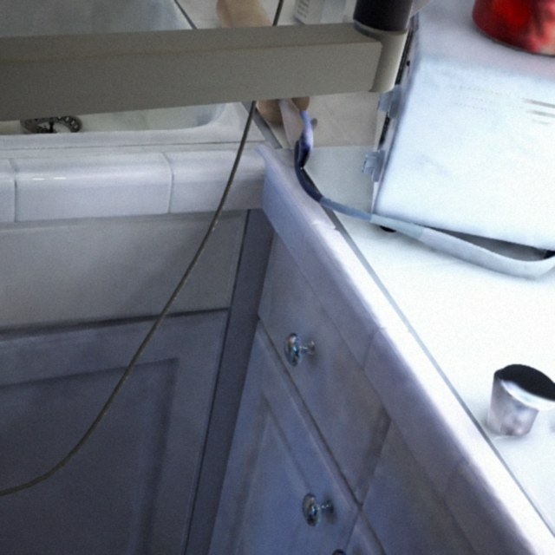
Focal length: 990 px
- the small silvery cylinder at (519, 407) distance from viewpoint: 770 mm
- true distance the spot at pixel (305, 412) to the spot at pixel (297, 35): 704 mm
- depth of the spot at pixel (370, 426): 919 mm
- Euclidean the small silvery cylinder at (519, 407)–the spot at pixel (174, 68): 484 mm
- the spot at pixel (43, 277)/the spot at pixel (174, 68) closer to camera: the spot at pixel (174, 68)
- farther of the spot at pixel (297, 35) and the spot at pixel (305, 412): the spot at pixel (305, 412)
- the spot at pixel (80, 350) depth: 1113 mm
